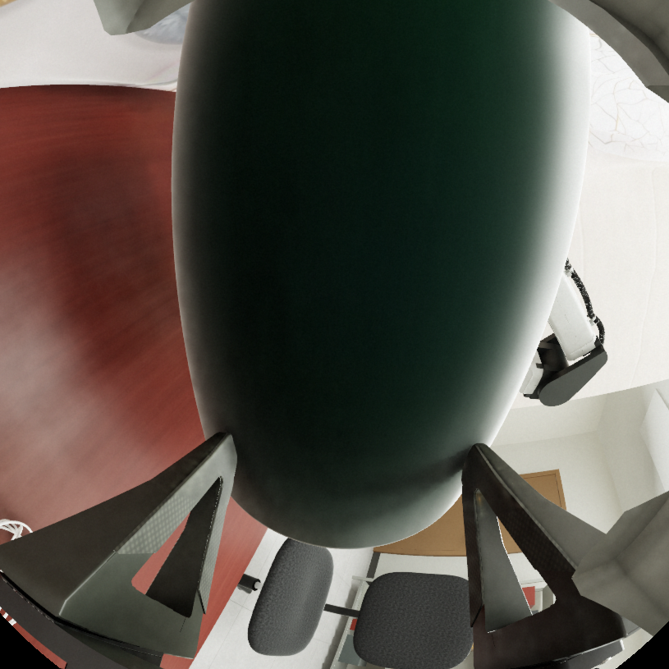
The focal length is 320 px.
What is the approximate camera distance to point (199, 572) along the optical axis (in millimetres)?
69

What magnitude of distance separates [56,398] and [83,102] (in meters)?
0.23

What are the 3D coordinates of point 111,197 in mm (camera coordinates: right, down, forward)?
(-179, -104, 189)

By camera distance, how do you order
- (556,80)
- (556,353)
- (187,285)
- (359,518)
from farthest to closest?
(556,353)
(359,518)
(187,285)
(556,80)

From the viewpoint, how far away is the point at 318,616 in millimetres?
843

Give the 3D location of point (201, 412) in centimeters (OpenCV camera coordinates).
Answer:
(-5.2, 3.2, 11.5)

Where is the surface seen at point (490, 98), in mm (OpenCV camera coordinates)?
(27, -39, 38)

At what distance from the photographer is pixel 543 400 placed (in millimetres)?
396

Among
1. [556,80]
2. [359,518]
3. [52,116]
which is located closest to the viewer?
[556,80]

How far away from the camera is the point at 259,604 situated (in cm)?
63.7

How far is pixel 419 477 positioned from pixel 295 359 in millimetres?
57

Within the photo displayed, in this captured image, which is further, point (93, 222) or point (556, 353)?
point (556, 353)

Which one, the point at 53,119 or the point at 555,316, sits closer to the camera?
the point at 53,119

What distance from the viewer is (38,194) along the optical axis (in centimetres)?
13.0

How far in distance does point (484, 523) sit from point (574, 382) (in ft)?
1.35

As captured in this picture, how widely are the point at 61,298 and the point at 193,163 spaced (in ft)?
0.60

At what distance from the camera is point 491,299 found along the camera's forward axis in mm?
59

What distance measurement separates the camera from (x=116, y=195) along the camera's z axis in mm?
194

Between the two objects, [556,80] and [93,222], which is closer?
[556,80]

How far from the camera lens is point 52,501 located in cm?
12.8

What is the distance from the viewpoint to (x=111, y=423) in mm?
186

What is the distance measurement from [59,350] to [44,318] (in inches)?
0.93

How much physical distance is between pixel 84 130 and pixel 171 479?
0.864 ft
